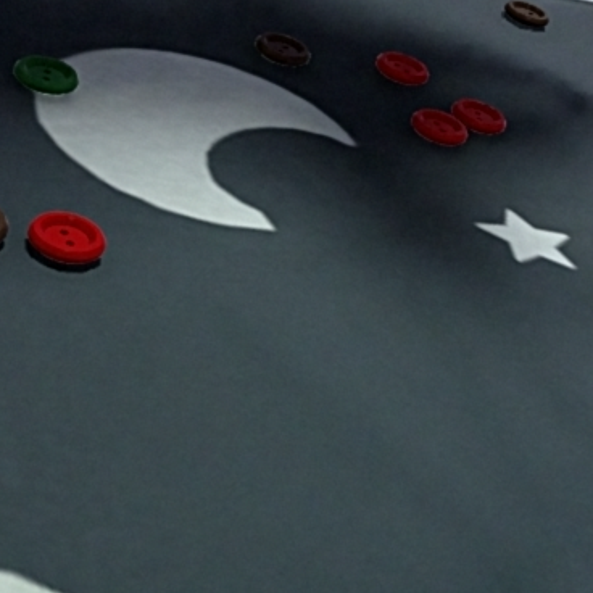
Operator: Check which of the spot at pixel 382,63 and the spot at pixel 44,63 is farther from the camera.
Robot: spot at pixel 382,63
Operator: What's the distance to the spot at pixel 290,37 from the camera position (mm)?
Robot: 289
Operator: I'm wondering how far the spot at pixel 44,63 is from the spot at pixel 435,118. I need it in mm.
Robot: 78
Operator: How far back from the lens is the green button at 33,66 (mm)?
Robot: 247
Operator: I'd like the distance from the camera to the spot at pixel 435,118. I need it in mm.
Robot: 280
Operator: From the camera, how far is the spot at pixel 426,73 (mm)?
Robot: 295
